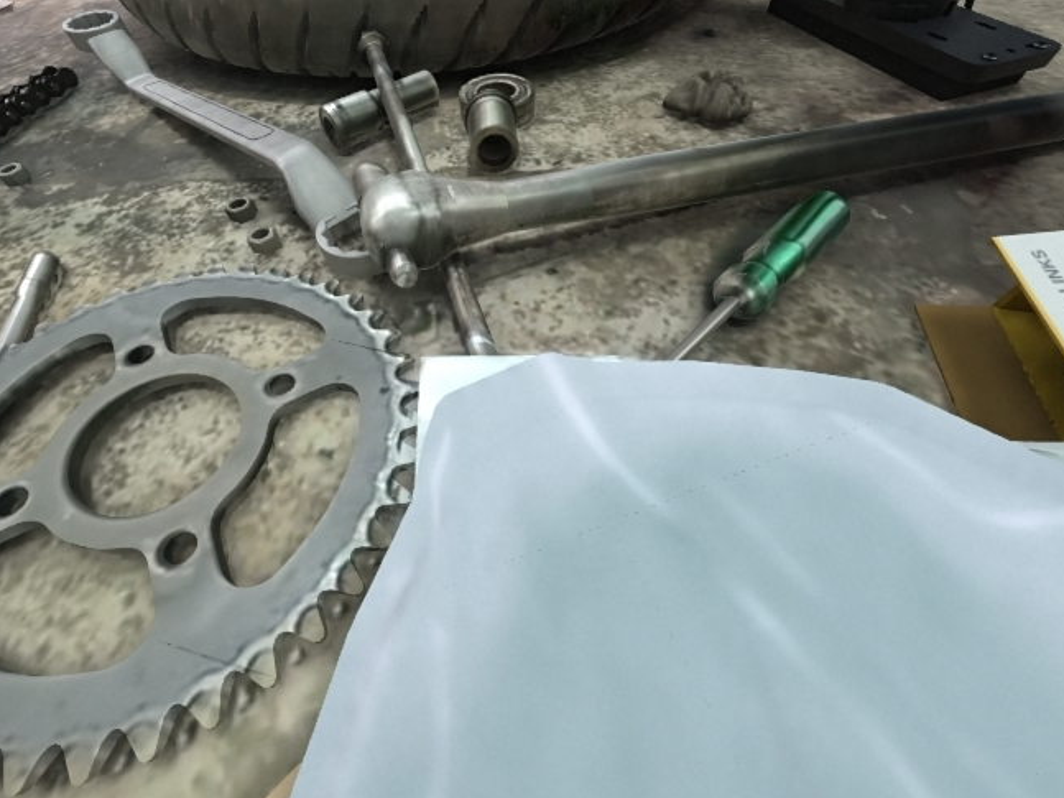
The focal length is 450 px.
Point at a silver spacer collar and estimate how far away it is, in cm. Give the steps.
Location: (492, 140)
Edges: (465, 131), (516, 128)
Span in the image = sqrt((516 - 465)^2 + (131 - 128)^2) = 51 px
Physical span: about 3.1 cm
Distance = focal length * physical span / span in the image = 450 * 3.1 / 51 = 27.4 cm
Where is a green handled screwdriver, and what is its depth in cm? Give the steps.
Location: (758, 275)
Edges: (737, 263), (774, 300)
Span in the image = sqrt((774 - 737)^2 + (300 - 263)^2) = 52 px
Physical span: about 2.1 cm
Distance = focal length * physical span / span in the image = 450 * 2.1 / 52 = 18.2 cm
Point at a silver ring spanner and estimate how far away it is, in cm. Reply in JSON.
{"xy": [331, 191], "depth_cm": 23.1}
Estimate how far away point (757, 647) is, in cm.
9.4
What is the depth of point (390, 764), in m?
0.099
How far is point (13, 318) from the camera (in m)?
0.211
